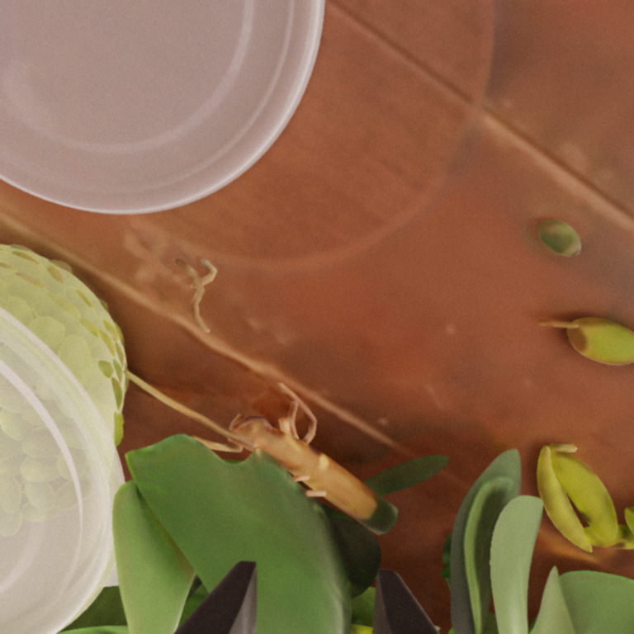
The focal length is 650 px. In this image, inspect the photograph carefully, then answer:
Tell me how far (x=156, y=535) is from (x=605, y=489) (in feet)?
0.550

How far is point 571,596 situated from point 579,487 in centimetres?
4.6

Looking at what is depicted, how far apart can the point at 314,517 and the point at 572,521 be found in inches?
3.83

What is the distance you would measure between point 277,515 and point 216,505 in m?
0.033

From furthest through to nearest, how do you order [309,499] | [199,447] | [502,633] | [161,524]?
1. [309,499]
2. [502,633]
3. [199,447]
4. [161,524]

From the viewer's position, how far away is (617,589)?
24.5 cm

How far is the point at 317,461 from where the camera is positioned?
0.206 meters

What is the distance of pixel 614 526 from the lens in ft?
0.766

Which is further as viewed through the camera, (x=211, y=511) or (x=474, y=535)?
(x=474, y=535)

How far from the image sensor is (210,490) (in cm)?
15.2

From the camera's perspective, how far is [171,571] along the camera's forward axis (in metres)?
0.138

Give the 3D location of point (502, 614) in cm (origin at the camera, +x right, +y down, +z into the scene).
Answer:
(5.5, 8.9, 19.3)

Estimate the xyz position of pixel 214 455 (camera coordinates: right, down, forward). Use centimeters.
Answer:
(-2.6, 3.5, 16.4)

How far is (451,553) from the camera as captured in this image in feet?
0.645

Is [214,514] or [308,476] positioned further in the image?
[308,476]

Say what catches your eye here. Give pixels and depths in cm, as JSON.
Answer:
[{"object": "small green pod", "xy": [608, 347], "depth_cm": 20.4}, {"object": "empty shell", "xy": [551, 500], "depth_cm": 22.9}]

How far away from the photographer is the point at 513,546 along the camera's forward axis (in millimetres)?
207

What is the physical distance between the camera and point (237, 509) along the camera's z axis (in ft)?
0.523
